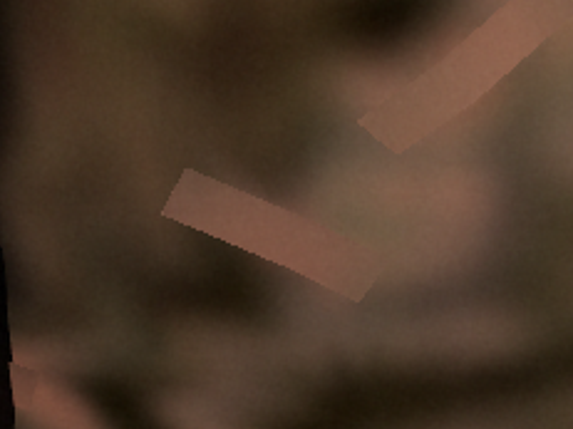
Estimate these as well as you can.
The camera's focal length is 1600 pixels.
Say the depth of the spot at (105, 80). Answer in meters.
roughly 0.095 m
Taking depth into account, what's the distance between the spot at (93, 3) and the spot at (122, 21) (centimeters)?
roughly 0.2 cm
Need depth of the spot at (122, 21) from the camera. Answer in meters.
roughly 0.093 m
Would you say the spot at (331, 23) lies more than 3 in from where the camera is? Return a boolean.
true
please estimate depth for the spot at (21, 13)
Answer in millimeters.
roughly 97 mm
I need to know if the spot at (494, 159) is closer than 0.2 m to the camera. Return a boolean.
true
